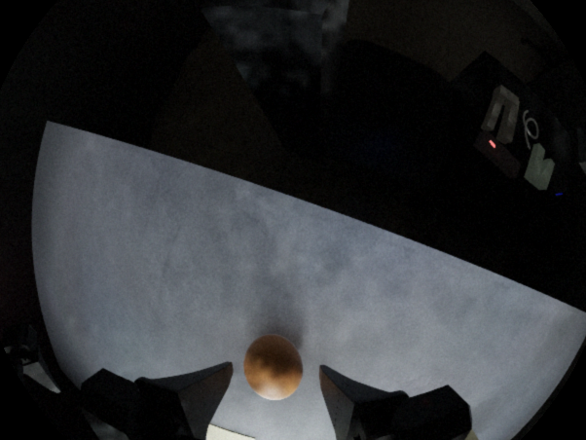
Depth reading at the long rectangular block at 504,163 (meters)? Round it. -> 0.38
Depth reading at the u-shaped block at 490,118 (meters)? Round it. -> 0.38
Depth reading at the v-shaped block at 537,178 (meters)? Round it. -> 0.37
Depth reading at the brown egg at 277,359 (meters)? Round it. -> 0.12
Depth reading at the spot at 452,242 (meters)? Round it. -> 0.84
Depth reading at the spot at 201,74 (meters)? Round it. -> 0.89
Can you estimate how far the brown egg at 277,359 is from the spot at 266,64 (meters)? Round it. -> 0.34
